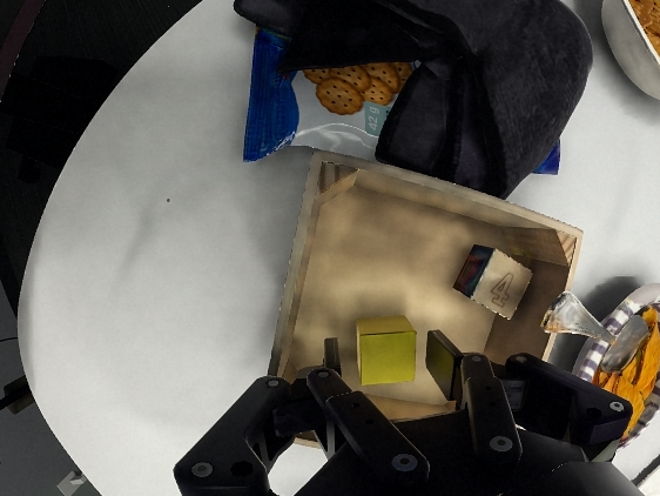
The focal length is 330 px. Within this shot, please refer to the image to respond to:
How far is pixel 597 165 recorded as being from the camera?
6.98 inches

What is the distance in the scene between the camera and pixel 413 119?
15.6 centimetres

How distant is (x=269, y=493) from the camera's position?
0.212 ft

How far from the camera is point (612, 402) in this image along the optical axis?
0.220 ft

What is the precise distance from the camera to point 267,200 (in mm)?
185

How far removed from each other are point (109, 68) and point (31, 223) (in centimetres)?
77.4

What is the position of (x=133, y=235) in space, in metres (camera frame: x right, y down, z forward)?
(-0.130, -0.009, 0.189)

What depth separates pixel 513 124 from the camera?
0.13 meters

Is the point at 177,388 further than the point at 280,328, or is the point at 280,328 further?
the point at 177,388

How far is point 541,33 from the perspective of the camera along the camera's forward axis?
10.9cm

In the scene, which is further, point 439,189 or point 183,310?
point 183,310

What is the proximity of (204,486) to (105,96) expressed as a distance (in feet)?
3.92

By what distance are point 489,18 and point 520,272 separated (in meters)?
0.13

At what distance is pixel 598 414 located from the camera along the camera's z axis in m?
0.07

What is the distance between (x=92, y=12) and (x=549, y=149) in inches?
67.10

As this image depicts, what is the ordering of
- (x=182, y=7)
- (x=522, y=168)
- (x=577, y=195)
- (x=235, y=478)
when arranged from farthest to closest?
(x=182, y=7)
(x=577, y=195)
(x=522, y=168)
(x=235, y=478)

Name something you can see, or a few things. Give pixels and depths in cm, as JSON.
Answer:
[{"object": "yellow block", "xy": [391, 336], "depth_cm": 15.7}, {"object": "corn chip", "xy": [648, 354], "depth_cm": 15.6}, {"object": "wooden block", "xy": [499, 282], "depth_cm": 15.4}]

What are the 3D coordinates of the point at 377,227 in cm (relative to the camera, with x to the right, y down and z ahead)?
(2.7, -1.2, 18.2)
